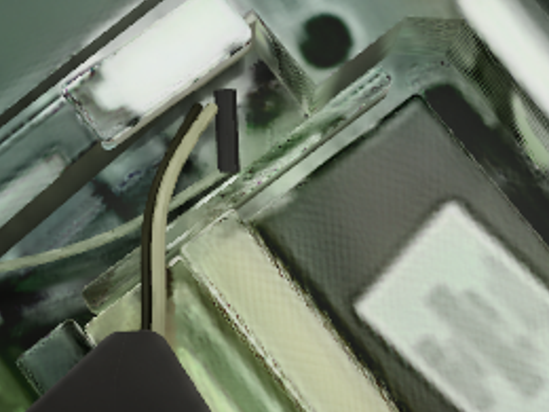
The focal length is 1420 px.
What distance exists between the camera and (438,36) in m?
0.160

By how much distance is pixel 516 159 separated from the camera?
0.164 m

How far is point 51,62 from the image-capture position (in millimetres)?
149

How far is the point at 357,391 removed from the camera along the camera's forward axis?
0.154 meters

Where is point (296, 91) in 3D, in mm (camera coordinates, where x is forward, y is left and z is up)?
(161, -2, 13)

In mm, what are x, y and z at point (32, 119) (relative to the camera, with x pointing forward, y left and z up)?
(152, 26, 9)

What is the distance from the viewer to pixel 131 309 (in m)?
0.152

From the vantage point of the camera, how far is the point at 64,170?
0.494 ft

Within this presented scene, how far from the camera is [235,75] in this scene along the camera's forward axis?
0.540ft

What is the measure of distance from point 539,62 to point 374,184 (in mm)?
22

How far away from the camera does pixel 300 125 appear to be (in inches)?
6.22
